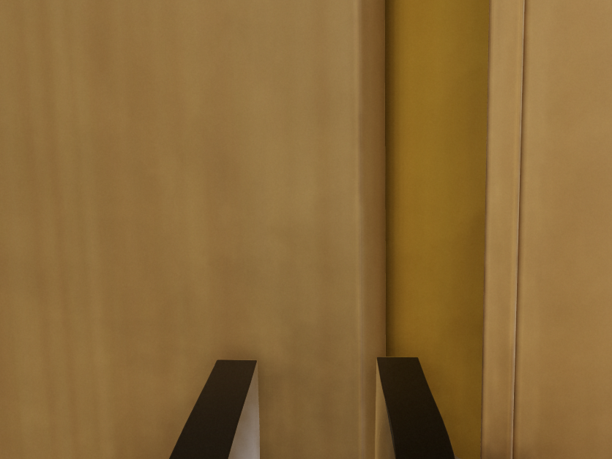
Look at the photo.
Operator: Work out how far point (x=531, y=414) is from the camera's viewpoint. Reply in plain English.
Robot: Measured from the camera, point (x=531, y=414) is 10.6 cm away.
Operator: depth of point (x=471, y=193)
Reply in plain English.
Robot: Point (x=471, y=193) appears at a camera distance of 12.4 cm.
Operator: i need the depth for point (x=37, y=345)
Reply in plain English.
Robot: The range from the camera to point (x=37, y=345) is 15.1 cm.
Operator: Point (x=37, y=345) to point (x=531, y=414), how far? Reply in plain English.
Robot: Point (x=37, y=345) and point (x=531, y=414) sit about 11.1 cm from each other.
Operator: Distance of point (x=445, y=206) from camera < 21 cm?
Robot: yes
